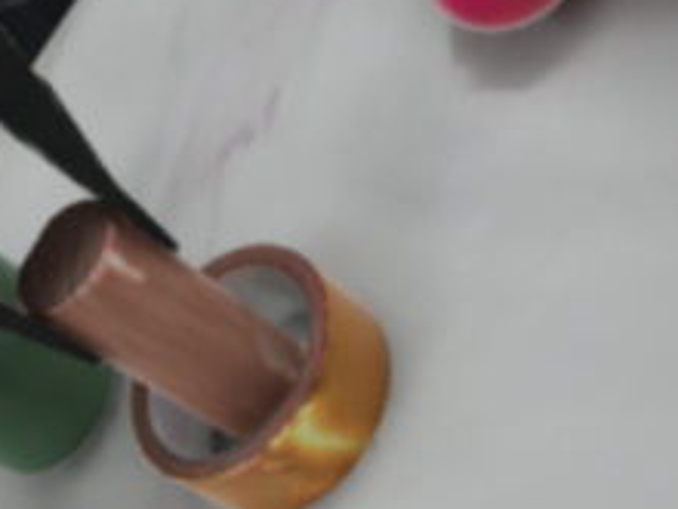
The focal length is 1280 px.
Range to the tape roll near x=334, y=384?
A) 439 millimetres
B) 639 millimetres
A
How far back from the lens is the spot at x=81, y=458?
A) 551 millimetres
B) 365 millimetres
A
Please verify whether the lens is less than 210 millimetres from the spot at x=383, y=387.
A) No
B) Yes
A
